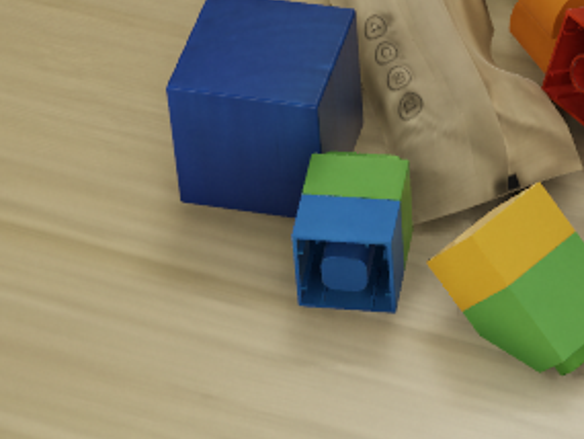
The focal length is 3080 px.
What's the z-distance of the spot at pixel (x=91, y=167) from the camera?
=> 104.4 cm.
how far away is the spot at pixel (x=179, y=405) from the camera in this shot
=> 96.2 cm.
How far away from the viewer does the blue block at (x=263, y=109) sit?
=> 98.7 cm.
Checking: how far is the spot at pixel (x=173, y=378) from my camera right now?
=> 97.0 cm.
